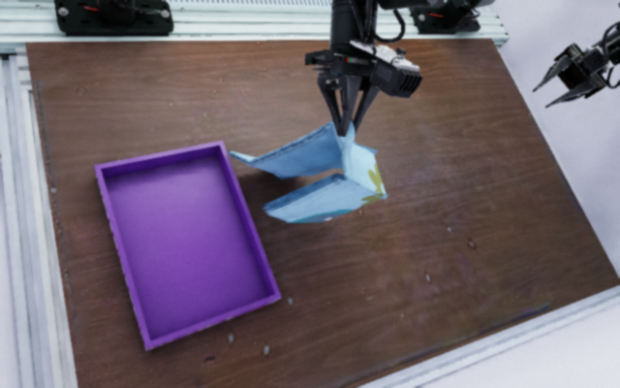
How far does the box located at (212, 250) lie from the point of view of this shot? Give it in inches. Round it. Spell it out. twenty-nine inches
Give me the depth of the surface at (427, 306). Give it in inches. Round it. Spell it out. thirty-three inches
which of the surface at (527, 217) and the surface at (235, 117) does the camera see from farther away the surface at (527, 217)
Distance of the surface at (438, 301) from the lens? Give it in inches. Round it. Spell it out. thirty-three inches
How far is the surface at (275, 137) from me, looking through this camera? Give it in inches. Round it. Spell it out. thirty-four inches
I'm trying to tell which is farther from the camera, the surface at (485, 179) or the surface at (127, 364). the surface at (485, 179)
